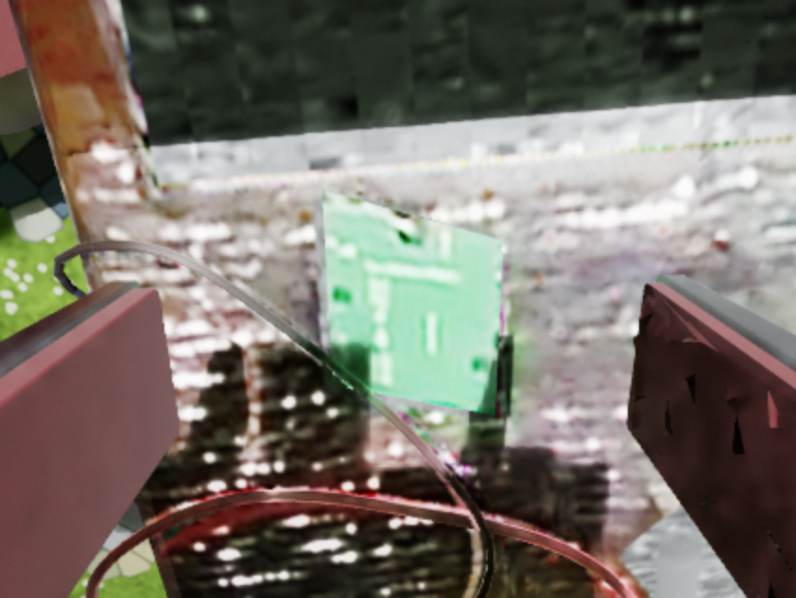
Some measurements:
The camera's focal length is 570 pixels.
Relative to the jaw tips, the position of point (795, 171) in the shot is higher.
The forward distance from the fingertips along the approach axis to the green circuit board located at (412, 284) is 2 inches.
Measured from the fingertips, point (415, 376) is 3 inches away.
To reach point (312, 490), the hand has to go left.
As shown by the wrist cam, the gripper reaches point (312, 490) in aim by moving down.
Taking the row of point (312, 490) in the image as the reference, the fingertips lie above it.
